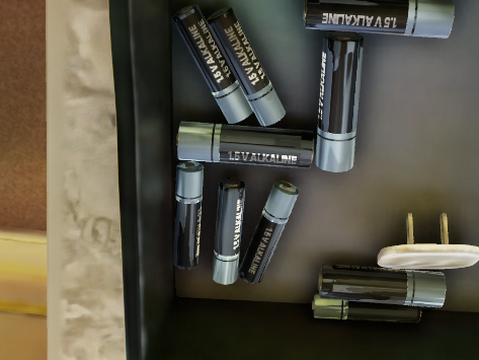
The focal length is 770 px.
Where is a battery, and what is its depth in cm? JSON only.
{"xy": [338, 14], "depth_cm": 25.6}
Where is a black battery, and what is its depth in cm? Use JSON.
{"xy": [347, 47], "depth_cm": 26.1}
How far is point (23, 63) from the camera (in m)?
0.891
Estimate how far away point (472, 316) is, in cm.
32.3
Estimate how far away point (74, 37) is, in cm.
28.4
